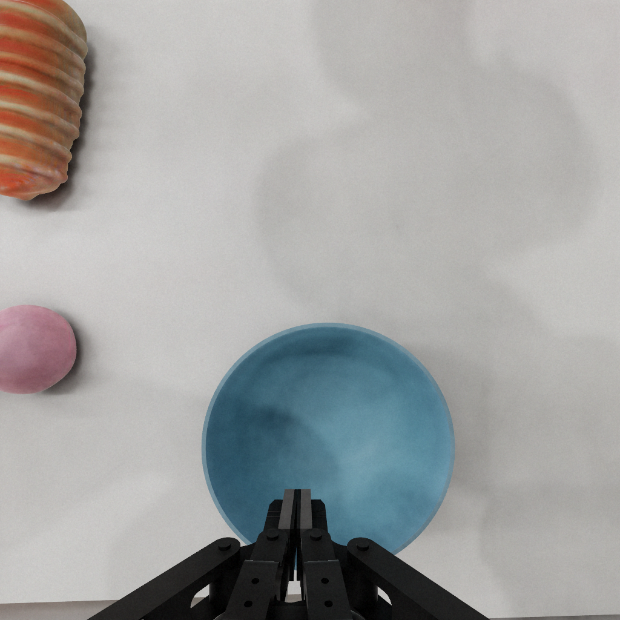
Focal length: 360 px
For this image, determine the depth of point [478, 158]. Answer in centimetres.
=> About 28.9 cm.
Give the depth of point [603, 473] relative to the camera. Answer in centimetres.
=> About 28.9 cm.
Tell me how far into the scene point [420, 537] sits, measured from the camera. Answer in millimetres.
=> About 290 mm.
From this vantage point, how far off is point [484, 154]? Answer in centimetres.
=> About 28.9 cm.
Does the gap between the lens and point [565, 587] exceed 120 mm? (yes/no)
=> Yes.
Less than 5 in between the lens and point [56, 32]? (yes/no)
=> No.
